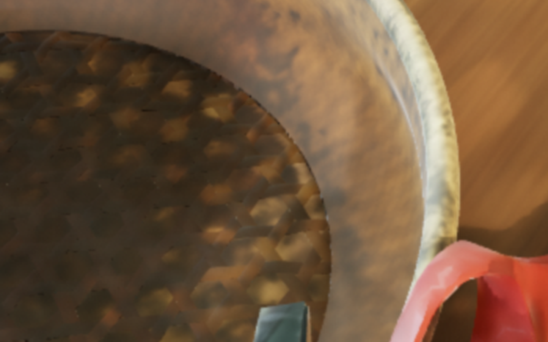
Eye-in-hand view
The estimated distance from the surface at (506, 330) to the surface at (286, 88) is 12 centimeters.
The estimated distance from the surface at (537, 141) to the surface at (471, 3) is 6 centimeters.
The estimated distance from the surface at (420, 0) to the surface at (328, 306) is 13 centimeters.
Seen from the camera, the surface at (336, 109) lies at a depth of 28 centimeters.
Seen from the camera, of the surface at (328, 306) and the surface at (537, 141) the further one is the surface at (537, 141).
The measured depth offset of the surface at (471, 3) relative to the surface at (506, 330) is 13 centimeters.
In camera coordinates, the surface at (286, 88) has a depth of 29 centimeters.
